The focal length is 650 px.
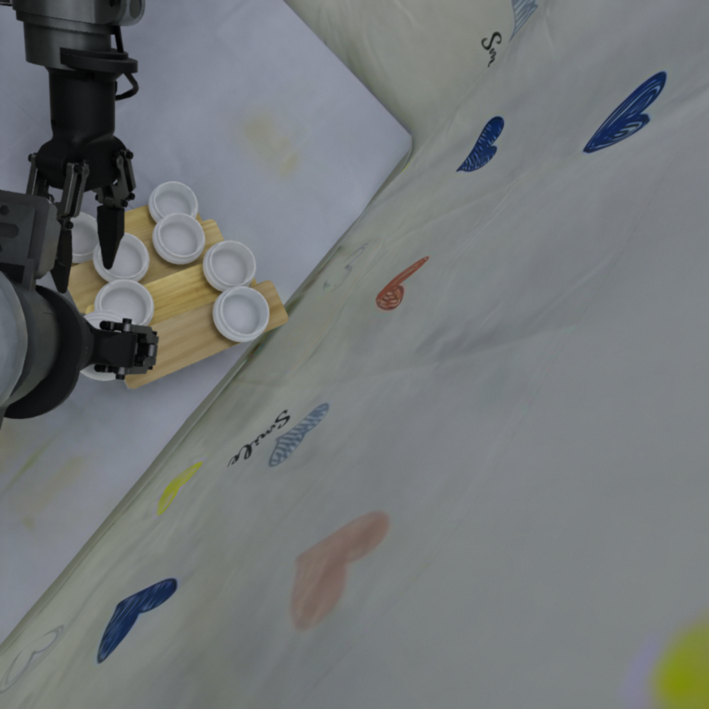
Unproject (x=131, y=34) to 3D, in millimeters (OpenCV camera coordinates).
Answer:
(-317, -454, 922)

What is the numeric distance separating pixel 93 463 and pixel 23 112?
1.525 feet

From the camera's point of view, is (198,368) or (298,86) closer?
(198,368)

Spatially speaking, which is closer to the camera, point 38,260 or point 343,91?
point 38,260

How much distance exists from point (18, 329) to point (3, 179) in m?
0.673

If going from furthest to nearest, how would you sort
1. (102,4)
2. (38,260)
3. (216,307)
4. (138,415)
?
(138,415) > (216,307) > (102,4) > (38,260)

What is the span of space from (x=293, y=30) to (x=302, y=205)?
0.293m

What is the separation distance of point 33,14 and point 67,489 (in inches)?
21.52

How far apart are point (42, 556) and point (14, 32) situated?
2.215 ft

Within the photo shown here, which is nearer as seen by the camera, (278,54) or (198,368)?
(198,368)

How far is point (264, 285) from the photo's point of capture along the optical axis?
75.6 centimetres

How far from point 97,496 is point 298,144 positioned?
1.946ft

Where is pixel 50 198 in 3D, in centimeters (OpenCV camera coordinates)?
(-24.8, -12.7, 52.8)

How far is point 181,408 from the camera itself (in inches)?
34.68

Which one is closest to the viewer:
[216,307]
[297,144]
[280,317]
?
[216,307]

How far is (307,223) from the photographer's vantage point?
3.291 feet

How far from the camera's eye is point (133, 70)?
0.507 meters

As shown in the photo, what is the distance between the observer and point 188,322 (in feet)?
2.338

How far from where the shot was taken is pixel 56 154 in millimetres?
508

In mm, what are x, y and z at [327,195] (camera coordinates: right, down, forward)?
(-43, -251, 1025)

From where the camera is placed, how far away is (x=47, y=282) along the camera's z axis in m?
0.829

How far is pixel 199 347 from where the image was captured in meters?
0.714

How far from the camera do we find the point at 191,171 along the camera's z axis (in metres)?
0.933
